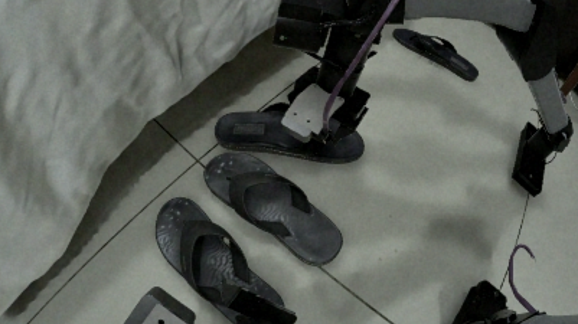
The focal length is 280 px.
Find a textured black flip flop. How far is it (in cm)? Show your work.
Position in the image: (244, 176)
Edges: (258, 228), (292, 181)
Size in pixels = sqrt((292 - 258)^2 + (228 - 181)^2) = 58 px
Physical size ≈ 8.9 cm
Distance from the camera = focal length * physical size / size in pixels = 280 * 8.9 / 58 = 43.0 cm
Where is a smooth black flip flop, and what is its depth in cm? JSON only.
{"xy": [457, 64], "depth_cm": 64.5}
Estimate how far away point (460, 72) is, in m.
0.629
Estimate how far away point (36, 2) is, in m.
0.174
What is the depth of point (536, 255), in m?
0.377
